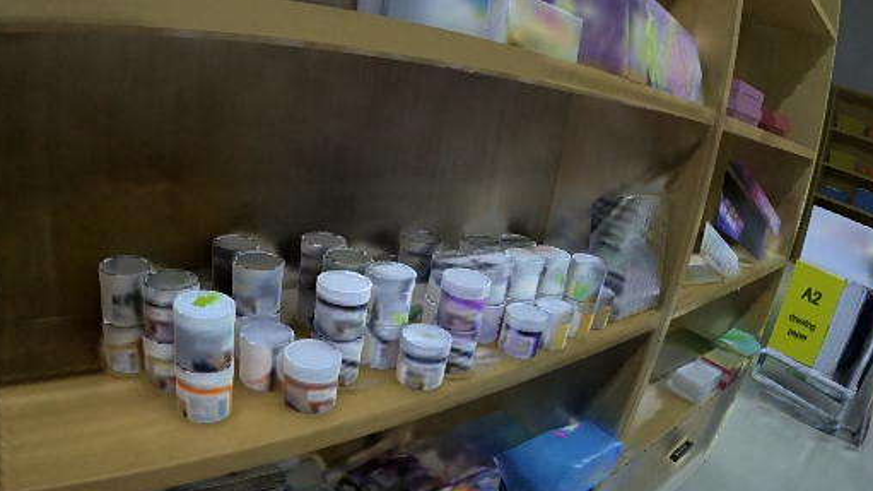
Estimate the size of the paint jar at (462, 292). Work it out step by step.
Actual size ≈ 7.1 cm
Opposite edges: (454, 329), (469, 268)
Size in pixels = sqrt((469 - 454)^2 + (329 - 268)^2) = 63 px
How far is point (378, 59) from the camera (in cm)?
71.1
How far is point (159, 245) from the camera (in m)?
0.631
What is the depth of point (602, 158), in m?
0.927
